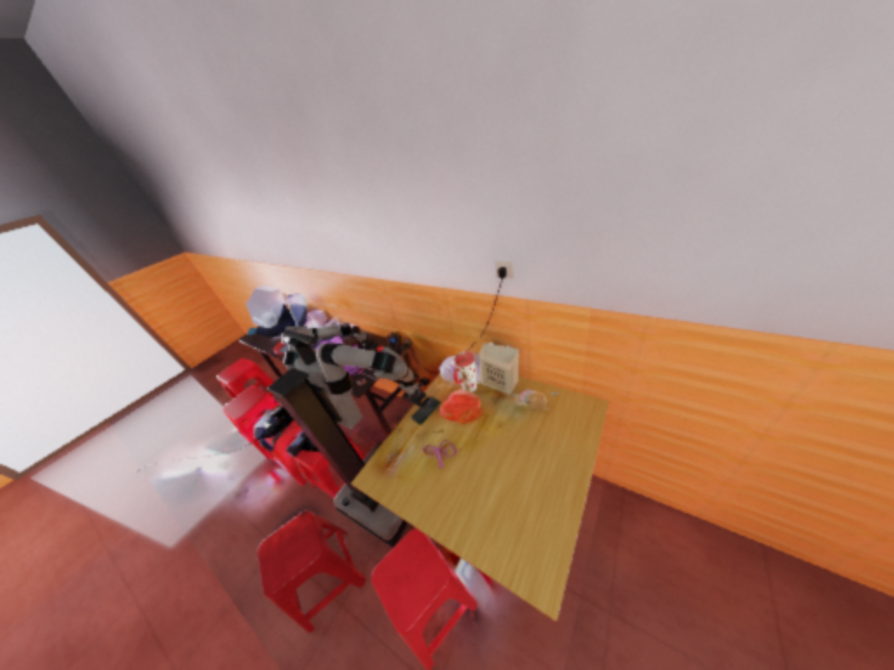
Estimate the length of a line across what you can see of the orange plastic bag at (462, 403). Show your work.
Real span: about 17.5 cm
Edges: (448, 418), (472, 394)
Span in pixels = sqrt((472 - 448)^2 + (418 - 394)^2) = 34 px
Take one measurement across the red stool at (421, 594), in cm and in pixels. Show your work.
Real span: about 45.9 cm
Edges: (389, 552), (448, 631)
Span in pixels = sqrt((448 - 389)^2 + (631 - 552)^2) = 99 px
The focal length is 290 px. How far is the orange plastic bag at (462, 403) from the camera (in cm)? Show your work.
Distance = focal length * real span / span in pixels = 290 * 17.5 / 34 = 149.3 cm
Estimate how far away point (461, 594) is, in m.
1.308
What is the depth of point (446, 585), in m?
1.194
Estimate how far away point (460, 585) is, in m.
1.298
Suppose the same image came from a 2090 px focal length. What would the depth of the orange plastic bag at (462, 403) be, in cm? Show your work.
Distance = focal length * real span / span in pixels = 2090 * 17.5 / 34 = 1075.7 cm
